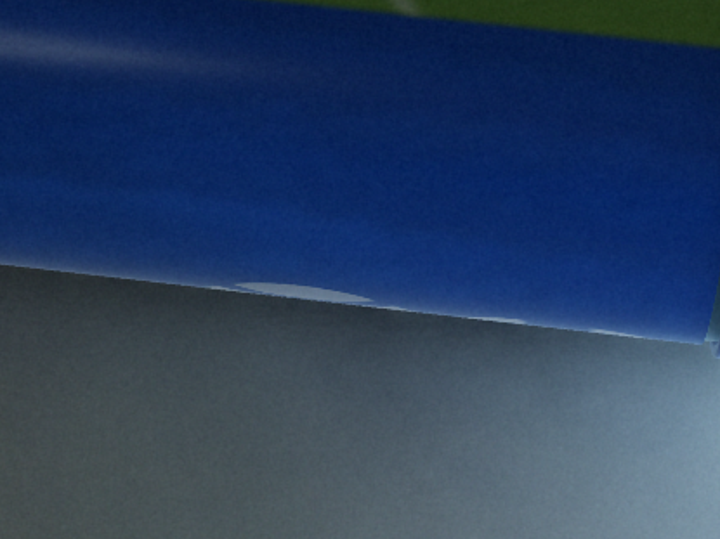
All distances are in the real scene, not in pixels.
### How much is the distance from the spot at (443, 378) to the spot at (52, 401)?
0.050 metres

### Give the depth of the spot at (443, 378) relative to the camera.
0.262 metres

### Tell me the distance from the camera to the spot at (526, 470).
0.256 metres

